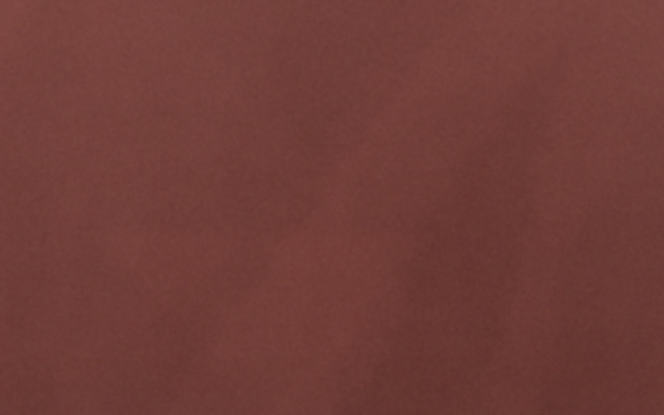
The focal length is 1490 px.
Point (397, 389) has a depth from the camera of 0.062m.
The photo places point (96, 179) at a depth of 0.057m.
Point (96, 179) and point (584, 144) sit about 0.019m from each other.
Point (584, 144) lies at roughly 0.057m from the camera.
As far as I can tell, point (203, 353) is 0.061m from the camera.
